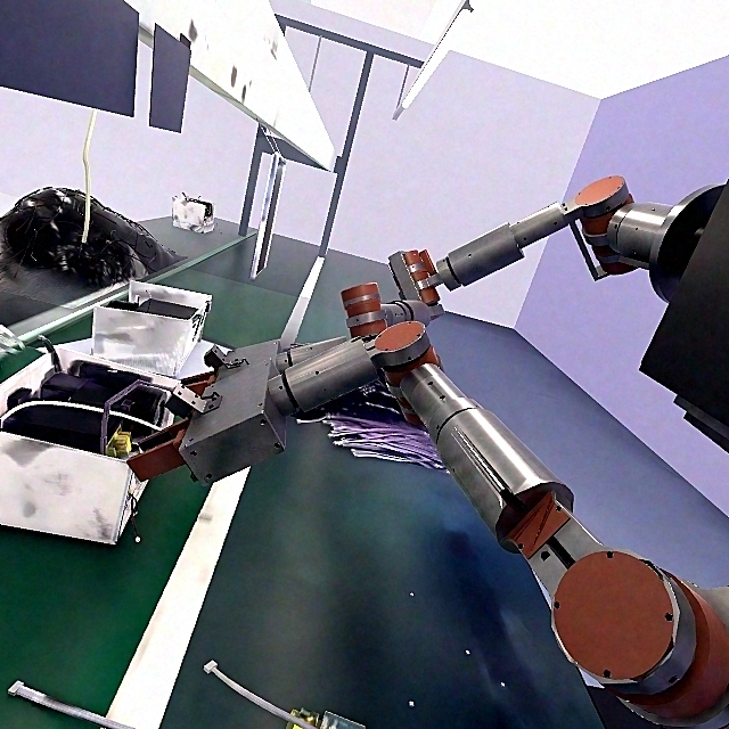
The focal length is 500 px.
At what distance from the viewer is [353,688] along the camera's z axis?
0.483 m

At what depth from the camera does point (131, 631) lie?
1.564 ft

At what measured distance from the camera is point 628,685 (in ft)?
0.775

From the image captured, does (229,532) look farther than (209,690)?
Yes

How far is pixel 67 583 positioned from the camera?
1.660 ft

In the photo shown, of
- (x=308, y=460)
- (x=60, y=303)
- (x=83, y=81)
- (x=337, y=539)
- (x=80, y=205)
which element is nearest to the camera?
(x=83, y=81)

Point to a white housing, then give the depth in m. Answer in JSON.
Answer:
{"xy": [152, 329], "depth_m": 0.943}

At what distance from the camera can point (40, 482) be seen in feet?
1.719

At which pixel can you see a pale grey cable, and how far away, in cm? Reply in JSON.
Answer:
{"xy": [301, 725], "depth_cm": 40.3}

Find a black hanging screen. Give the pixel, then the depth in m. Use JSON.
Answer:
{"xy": [259, 247], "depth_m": 0.609}

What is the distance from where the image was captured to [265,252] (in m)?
0.705

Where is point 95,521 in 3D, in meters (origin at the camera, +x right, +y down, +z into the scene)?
(-0.291, 0.169, 0.544)

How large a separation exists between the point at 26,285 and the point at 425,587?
3.823 feet

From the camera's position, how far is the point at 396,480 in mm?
863

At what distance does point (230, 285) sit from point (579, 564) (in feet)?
5.542

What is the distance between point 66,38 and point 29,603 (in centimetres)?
50.2

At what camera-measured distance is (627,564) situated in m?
0.262

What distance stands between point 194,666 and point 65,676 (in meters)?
0.104

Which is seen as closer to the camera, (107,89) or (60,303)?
(107,89)

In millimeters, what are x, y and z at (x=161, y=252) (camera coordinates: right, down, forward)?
(-736, -406, 1826)
